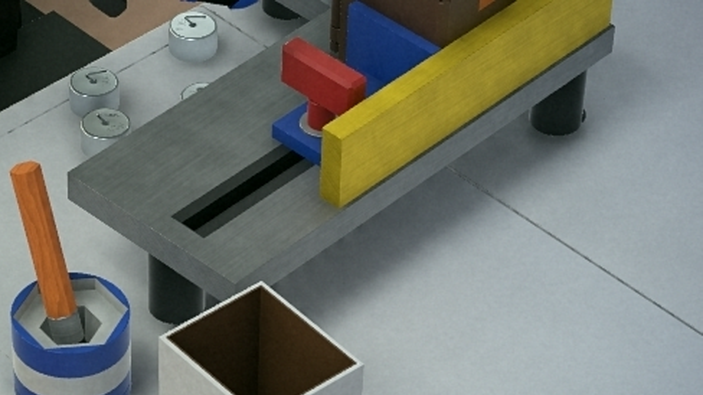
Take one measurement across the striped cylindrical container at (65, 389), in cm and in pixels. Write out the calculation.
Real size ≈ 5.1 cm
Edges: (13, 348), (131, 348)
Size in pixels = 131 − 13 = 118 px
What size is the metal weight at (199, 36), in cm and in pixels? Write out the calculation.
Real size ≈ 2.4 cm
Edges: (168, 36), (217, 36)
Size in pixels = 217 − 168 = 49 px
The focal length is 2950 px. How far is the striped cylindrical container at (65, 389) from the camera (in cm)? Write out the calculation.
Depth = focal length × real size / size in pixels = 2950 × 5.1 / 118 = 127.5 cm
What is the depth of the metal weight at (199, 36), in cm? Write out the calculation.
Depth = focal length × real size / size in pixels = 2950 × 2.4 / 49 = 144.5 cm
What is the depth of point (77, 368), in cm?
127.1
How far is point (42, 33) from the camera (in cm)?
179.9
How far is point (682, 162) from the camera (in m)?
1.437
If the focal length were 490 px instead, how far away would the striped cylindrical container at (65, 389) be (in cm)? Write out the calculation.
Depth = focal length × real size / size in pixels = 490 × 5.1 / 118 = 21.2 cm
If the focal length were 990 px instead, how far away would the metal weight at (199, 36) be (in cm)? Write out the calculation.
Depth = focal length × real size / size in pixels = 990 × 2.4 / 49 = 48.5 cm
